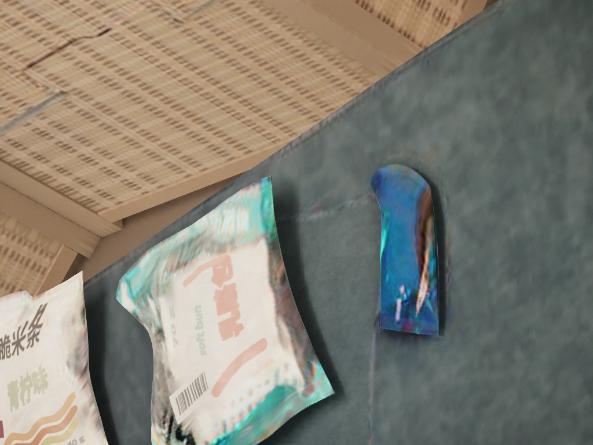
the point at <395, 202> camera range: 1.71 m
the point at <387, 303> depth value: 1.69 m
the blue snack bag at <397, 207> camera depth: 1.70 m
